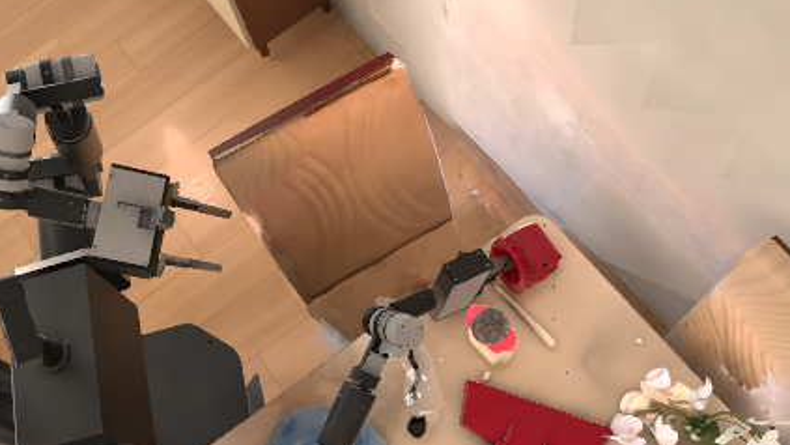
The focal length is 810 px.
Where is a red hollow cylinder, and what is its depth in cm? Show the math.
Pixel: (525, 245)
Edge pixels: (507, 235), (542, 281)
Apparent size = √((542 − 507)² + (281 − 235)²) = 58 px
Actual size ≈ 10.5 cm
Distance = focal length × actual size ÷ apparent size = 810 × 10.5 ÷ 58 = 146.6 cm
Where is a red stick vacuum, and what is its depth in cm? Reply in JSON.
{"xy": [564, 444], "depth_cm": 137.8}
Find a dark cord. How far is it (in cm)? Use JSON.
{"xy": [423, 382], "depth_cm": 147.3}
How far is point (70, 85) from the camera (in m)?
1.304
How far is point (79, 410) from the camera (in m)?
1.412
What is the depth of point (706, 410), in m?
1.380
